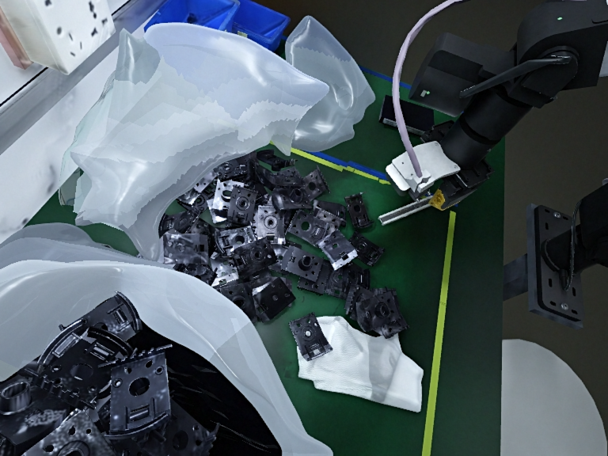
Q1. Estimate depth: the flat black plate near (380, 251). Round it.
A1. about 0.52 m

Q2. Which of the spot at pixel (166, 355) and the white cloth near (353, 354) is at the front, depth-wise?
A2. the spot at pixel (166, 355)

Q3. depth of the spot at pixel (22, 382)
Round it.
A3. about 0.24 m

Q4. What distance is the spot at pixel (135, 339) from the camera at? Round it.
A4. about 0.31 m

